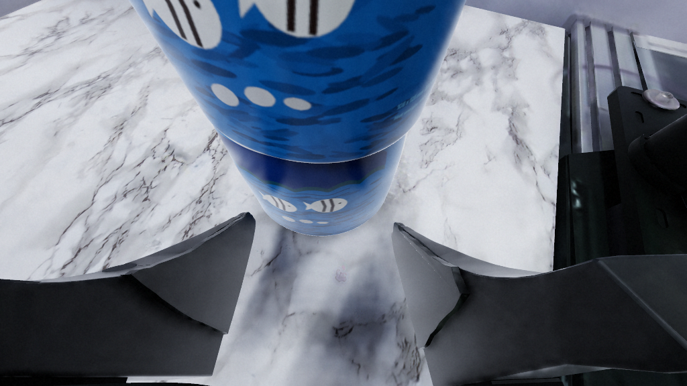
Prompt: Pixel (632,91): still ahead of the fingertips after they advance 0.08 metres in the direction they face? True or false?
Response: true

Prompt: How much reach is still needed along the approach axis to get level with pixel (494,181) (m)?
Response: Roughly 0.066 metres.

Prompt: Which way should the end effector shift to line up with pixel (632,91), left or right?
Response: From what I can see, right.

